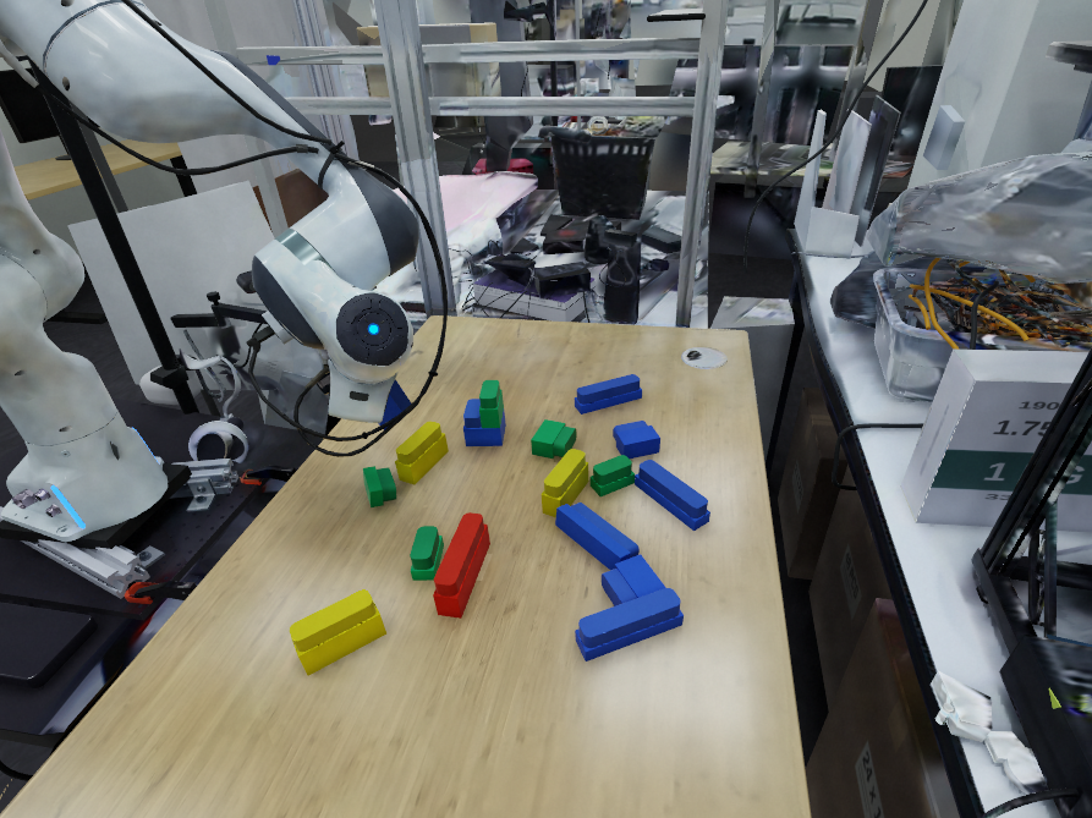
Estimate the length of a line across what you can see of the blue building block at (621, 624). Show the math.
True size ≈ 12.9 cm
Edge pixels: (576, 642), (679, 603)
Apparent size = √((679 - 576)² + (642 - 603)²) = 110 px
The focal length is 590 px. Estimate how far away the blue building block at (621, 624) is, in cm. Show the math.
Depth = focal length · true size / apparent size = 590 · 12.9 / 110 = 69.2 cm
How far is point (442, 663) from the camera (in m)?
0.683
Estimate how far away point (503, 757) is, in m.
0.595
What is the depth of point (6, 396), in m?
0.737
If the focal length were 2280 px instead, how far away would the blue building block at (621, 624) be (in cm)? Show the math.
Depth = focal length · true size / apparent size = 2280 · 12.9 / 110 = 267.4 cm
